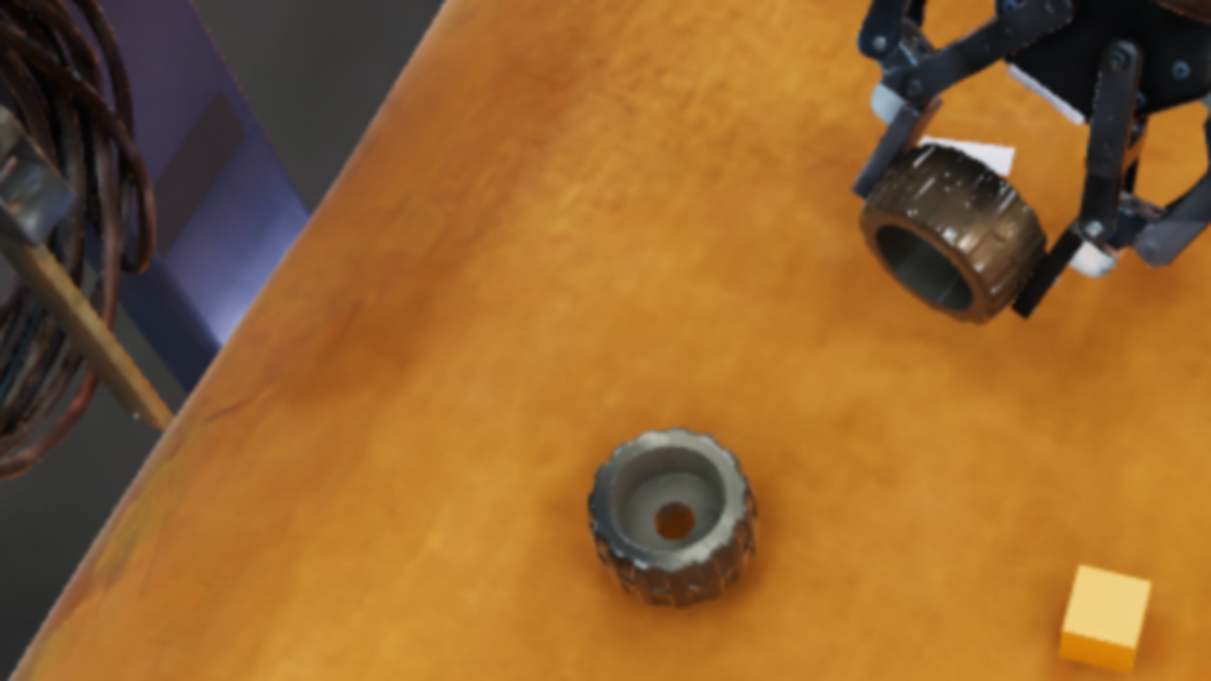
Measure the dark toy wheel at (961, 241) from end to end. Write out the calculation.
Actual span ≈ 6.0 cm
Endpoints: (889, 170), (1016, 296)
Span in the image = √((1016 − 889)² + (296 − 170)²) = 179 px
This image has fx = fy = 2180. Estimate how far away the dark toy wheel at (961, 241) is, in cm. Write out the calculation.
Depth = focal length × actual span / span in the image = 2180 × 6.0 / 179 = 73.1 cm
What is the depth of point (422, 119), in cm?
92.9
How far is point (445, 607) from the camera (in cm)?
79.7
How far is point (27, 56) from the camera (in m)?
0.676
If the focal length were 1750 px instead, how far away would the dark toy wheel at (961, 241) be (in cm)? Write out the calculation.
Depth = focal length × actual span / span in the image = 1750 × 6.0 / 179 = 58.7 cm
